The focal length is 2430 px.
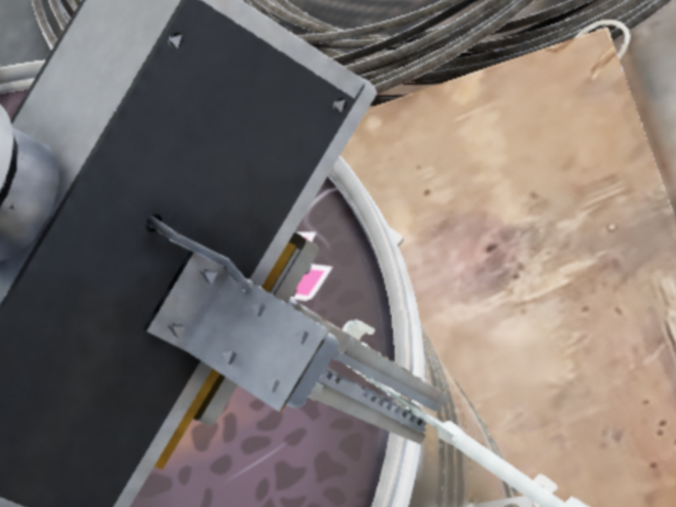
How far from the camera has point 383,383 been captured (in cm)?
78.0

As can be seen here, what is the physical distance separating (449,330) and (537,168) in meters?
0.124

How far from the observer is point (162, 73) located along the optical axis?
66.6 cm

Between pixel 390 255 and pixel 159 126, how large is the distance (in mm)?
281

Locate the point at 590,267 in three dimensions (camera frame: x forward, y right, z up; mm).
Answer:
(1473, 153, -8)

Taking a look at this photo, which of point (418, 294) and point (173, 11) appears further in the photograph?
point (418, 294)

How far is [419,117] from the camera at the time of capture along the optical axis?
1589 mm

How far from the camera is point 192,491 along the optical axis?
918 mm

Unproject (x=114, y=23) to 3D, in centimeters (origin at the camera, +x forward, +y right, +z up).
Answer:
(67.8, -6.2, 6.4)

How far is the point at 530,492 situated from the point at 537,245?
0.753 meters

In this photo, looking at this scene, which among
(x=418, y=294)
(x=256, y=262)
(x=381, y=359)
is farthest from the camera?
(x=418, y=294)

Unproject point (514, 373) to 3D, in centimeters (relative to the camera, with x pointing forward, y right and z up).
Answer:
(145.1, 10.6, -7.1)

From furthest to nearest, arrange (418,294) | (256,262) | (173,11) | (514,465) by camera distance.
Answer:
1. (418,294)
2. (514,465)
3. (256,262)
4. (173,11)

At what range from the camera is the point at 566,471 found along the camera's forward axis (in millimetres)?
1400

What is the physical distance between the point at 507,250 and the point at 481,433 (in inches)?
17.99

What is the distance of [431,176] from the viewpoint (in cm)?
155.7

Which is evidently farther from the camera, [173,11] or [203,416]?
[203,416]

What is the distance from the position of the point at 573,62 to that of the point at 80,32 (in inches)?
35.80

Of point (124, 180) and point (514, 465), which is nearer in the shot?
point (124, 180)

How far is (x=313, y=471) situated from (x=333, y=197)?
5.05 inches

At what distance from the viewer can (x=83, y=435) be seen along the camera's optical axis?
69.6cm

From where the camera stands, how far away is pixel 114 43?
2.215ft

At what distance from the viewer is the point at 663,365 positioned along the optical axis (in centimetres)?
141.6
